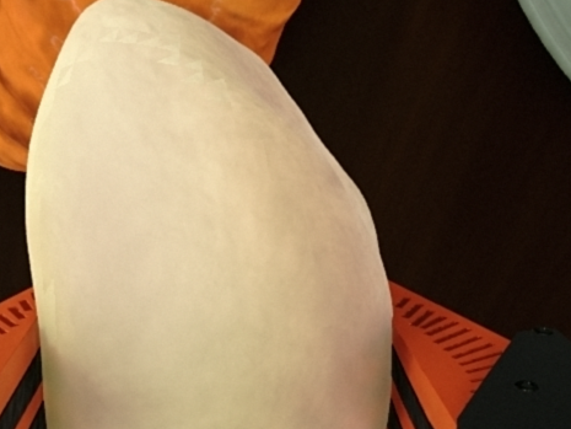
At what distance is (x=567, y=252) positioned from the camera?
25.8 cm

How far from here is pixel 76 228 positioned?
0.126 meters

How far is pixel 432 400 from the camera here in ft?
0.405

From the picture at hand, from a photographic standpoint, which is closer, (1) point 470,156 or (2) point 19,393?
(2) point 19,393

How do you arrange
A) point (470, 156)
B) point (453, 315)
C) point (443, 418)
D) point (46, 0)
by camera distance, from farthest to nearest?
1. point (470, 156)
2. point (46, 0)
3. point (453, 315)
4. point (443, 418)

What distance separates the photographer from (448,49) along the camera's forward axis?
0.229 m

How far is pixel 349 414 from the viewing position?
13.4cm

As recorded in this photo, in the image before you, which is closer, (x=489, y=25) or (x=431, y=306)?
(x=431, y=306)

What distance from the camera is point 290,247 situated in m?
0.122

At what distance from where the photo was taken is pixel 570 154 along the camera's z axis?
24.0 cm

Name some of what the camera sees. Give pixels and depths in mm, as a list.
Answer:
- pale bun [262, 271]: 121 mm

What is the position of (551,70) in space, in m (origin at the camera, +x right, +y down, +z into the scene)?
(0.071, -0.038, 0.228)

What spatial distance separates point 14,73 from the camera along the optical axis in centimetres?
20.1

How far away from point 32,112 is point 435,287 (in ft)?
0.451

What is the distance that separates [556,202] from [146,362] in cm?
16.1

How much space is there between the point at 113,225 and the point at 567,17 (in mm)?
135

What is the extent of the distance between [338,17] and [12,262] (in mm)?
146

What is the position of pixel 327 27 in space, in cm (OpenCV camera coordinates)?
(1.1, -5.1, 23.0)
